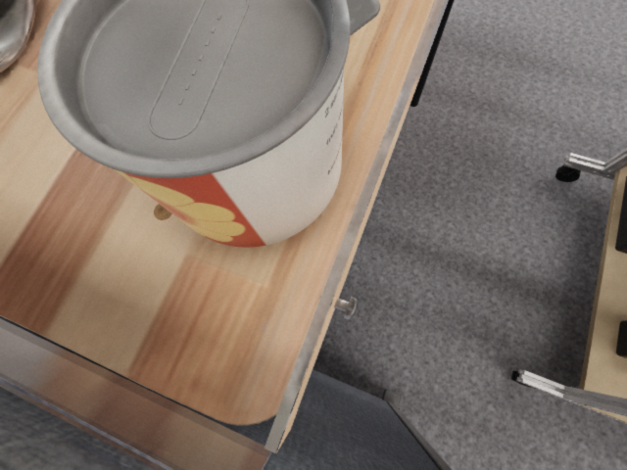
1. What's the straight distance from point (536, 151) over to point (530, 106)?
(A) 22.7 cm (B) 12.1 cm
(B)
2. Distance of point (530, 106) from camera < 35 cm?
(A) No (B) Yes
(A)
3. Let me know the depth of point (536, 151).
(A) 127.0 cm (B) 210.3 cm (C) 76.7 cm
(C)
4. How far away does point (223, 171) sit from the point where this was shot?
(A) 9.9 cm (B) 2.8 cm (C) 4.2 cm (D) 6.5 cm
(D)
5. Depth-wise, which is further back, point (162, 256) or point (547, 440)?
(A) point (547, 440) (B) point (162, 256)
(A)
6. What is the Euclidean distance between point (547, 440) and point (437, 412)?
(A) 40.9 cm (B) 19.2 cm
(B)
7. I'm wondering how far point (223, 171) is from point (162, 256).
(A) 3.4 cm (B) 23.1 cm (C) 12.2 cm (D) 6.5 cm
(D)
